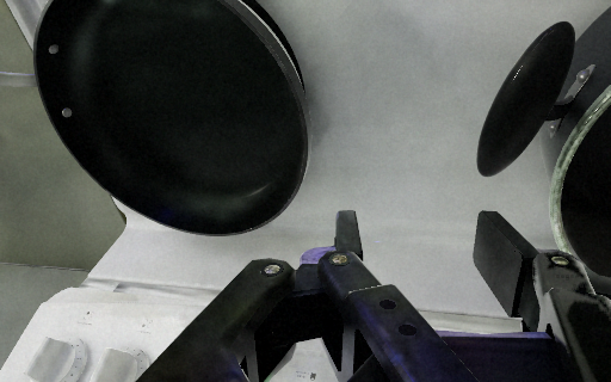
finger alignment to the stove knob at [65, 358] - left 27.2 cm, down 21.2 cm
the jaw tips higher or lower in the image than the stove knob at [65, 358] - higher
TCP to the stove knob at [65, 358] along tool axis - 16.3 cm
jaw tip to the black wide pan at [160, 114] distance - 35.1 cm
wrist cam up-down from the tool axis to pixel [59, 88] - up 2.2 cm
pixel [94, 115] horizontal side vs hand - left
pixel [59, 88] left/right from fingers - left 29.6 cm
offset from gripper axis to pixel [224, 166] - left 14.0 cm, down 6.1 cm
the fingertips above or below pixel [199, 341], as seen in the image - above
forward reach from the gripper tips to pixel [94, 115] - 29.9 cm
